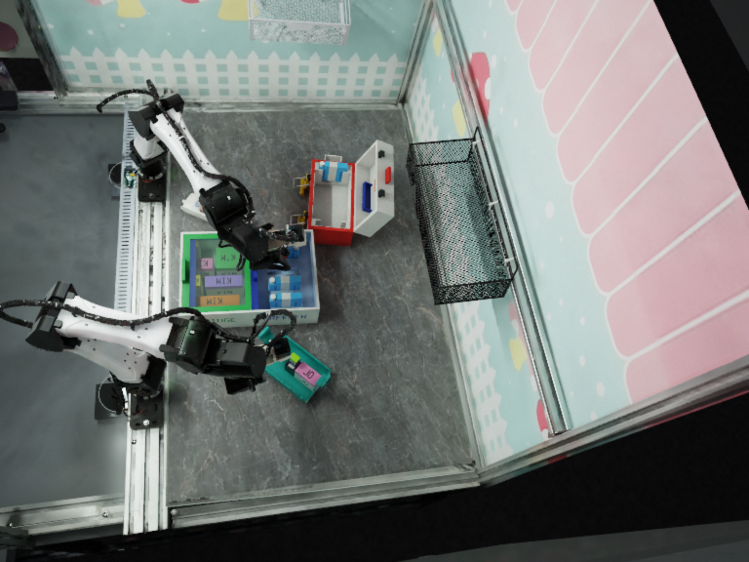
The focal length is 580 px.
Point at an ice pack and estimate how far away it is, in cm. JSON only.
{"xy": [284, 283], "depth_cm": 145.7}
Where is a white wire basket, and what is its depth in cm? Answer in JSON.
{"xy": [294, 24], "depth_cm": 142.0}
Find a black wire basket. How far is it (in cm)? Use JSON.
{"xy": [421, 215], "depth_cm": 123.8}
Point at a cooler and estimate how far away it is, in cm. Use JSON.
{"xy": [369, 196], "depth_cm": 161.0}
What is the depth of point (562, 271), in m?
1.047
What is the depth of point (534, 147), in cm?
113.0
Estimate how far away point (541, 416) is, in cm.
114.2
